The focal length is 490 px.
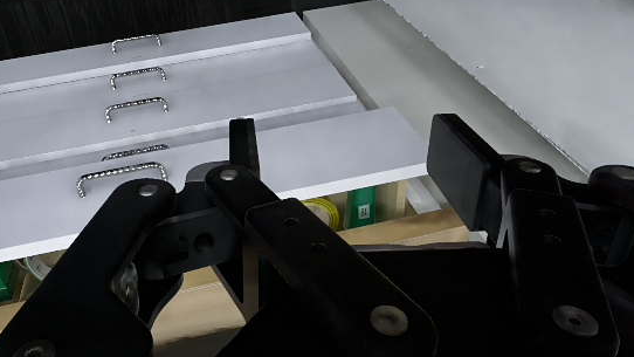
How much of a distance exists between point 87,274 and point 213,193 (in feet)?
0.118

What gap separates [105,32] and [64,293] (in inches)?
50.34

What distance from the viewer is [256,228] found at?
0.093m

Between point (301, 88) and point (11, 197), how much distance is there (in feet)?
1.680

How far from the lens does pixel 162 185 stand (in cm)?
10.9

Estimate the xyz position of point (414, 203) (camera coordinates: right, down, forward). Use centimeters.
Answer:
(12.7, 3.1, 69.9)

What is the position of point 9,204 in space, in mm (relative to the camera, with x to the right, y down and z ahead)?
(-379, 32, 565)

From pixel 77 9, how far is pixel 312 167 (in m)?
0.882

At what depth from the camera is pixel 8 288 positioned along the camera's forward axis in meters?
0.591

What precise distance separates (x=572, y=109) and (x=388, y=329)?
0.797 m

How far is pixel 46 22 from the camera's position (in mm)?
1123

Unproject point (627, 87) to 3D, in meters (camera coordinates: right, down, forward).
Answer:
(0.462, -0.143, 0.806)

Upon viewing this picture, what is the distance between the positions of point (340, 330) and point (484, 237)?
573 millimetres

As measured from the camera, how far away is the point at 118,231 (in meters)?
0.093

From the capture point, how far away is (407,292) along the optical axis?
0.289 ft

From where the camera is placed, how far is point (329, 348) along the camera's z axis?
0.076m

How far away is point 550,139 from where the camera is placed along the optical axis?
0.728 m

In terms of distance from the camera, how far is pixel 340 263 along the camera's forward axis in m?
0.083
